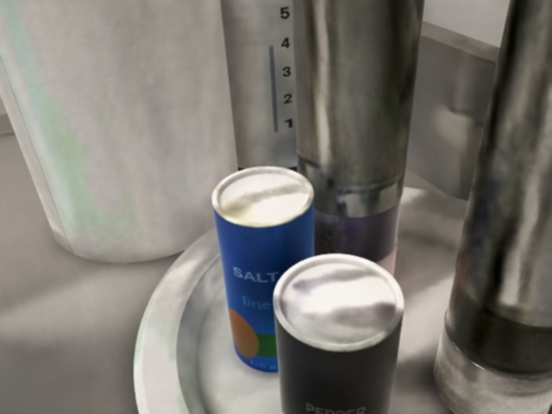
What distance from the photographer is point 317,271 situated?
182mm

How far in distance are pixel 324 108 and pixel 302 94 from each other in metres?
0.013

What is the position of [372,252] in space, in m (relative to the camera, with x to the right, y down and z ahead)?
(0.045, 0.021, 0.251)

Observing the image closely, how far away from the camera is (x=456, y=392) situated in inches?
8.85

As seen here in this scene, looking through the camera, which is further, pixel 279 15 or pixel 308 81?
pixel 279 15

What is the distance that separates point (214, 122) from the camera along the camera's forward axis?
0.309m

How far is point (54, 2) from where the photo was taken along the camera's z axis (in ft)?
0.762

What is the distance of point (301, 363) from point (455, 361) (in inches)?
3.40

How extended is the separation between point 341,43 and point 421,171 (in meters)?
0.206

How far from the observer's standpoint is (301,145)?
0.760ft

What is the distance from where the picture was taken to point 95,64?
25.0cm

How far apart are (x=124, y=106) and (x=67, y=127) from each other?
1.24 inches

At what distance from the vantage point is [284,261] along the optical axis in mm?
212

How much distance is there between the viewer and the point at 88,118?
0.266m

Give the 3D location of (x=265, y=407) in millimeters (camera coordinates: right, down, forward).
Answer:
(-5, 89, 240)

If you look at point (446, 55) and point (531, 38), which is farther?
point (446, 55)
